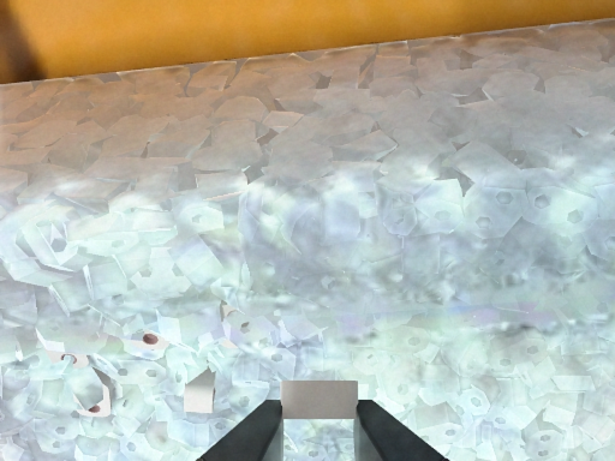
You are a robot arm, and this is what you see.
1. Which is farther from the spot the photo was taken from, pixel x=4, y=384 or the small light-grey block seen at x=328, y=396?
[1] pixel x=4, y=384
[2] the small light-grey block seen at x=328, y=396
1
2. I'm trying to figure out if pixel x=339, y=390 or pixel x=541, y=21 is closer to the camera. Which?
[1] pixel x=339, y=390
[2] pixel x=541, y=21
1
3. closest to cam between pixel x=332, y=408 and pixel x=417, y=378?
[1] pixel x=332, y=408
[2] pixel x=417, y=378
1
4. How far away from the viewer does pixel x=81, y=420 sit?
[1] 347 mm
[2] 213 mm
2
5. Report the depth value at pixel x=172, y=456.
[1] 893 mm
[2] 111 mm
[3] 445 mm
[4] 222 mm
4
